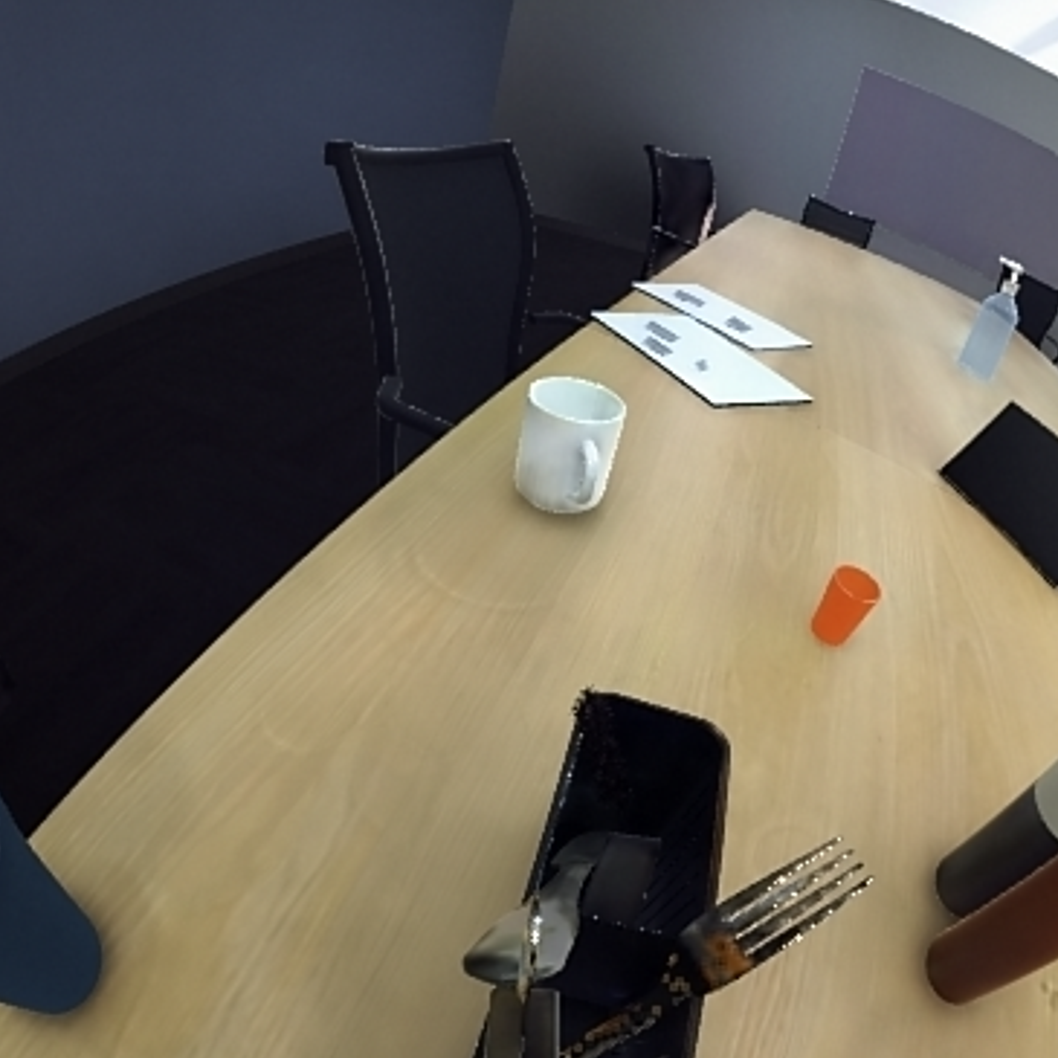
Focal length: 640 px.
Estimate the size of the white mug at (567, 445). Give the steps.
True span ≈ 11.5 cm
Edges: (554, 513), (581, 380)
Span in the image = √((581 − 554)² + (513 − 380)²) = 136 px
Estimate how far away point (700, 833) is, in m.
0.228
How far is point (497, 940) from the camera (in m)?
0.127
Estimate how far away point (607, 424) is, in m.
0.469
